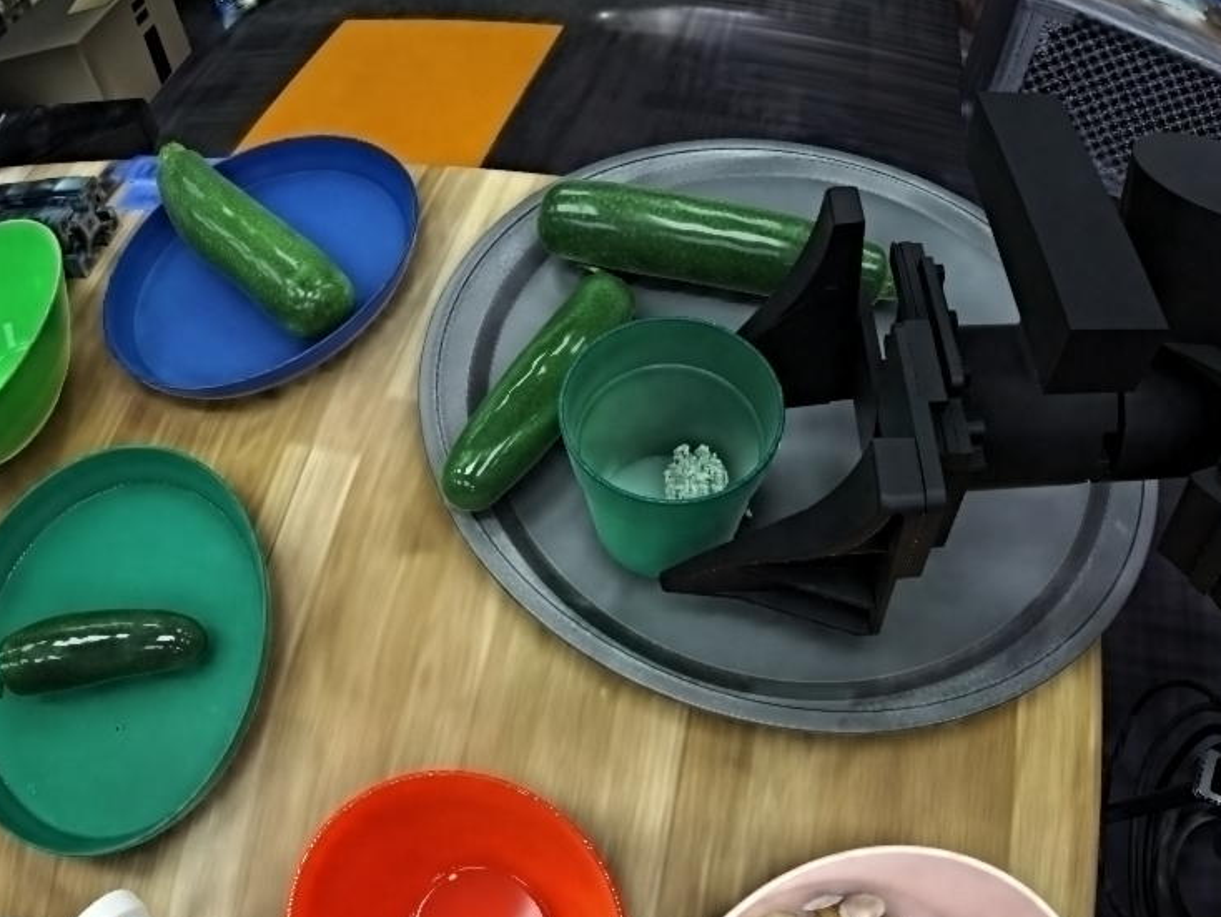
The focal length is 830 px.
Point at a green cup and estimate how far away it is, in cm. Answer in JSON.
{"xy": [634, 390], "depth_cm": 31.0}
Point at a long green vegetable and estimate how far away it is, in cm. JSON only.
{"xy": [737, 248], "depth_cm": 36.7}
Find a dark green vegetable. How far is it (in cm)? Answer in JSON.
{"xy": [105, 646], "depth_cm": 26.6}
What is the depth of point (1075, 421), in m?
0.246
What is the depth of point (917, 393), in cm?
21.7
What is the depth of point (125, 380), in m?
0.353
